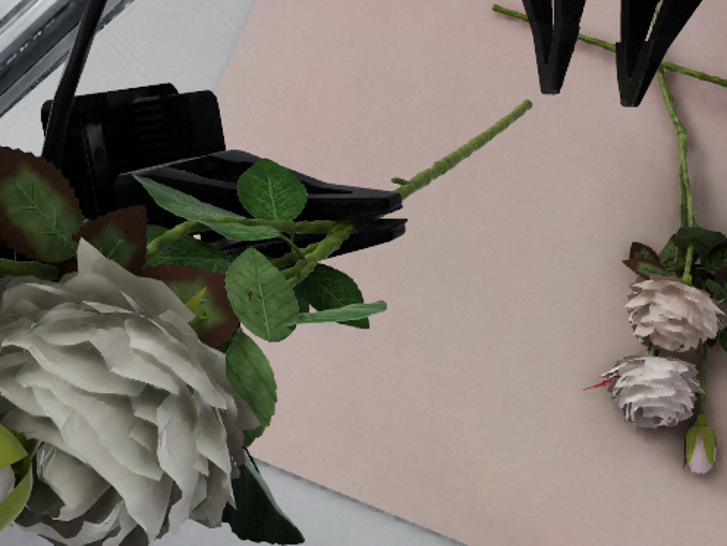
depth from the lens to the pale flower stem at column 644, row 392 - 82 cm.
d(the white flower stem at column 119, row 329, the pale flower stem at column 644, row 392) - 62 cm.
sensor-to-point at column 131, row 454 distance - 24 cm.
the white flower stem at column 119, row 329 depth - 24 cm.
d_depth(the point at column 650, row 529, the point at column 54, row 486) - 61 cm.
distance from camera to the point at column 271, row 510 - 29 cm.
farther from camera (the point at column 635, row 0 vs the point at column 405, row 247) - The point at column 405, row 247.
